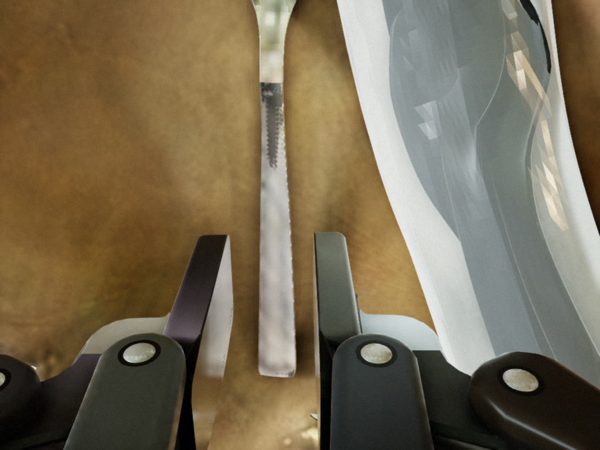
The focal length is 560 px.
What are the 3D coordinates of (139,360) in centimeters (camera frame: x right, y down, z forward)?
(-2.2, 1.8, 7.7)

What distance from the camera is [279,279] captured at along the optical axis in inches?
6.58

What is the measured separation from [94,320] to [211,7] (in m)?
0.09

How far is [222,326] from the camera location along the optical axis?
0.11 meters

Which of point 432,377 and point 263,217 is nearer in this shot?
point 432,377

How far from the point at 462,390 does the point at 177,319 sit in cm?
4.4

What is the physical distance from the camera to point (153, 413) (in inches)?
2.68

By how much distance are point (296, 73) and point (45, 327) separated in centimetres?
9.5

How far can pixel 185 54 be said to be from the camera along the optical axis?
0.15 m

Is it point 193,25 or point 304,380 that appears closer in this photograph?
point 193,25

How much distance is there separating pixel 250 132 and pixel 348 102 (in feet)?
0.09

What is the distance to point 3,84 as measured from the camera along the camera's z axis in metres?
0.14

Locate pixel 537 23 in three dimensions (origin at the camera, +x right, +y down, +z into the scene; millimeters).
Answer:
(48, -41, 114)

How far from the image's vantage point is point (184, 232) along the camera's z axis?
164 mm

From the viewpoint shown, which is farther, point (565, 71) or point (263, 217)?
point (263, 217)

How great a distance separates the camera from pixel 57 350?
5.95 inches

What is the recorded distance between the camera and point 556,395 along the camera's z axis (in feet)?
0.23
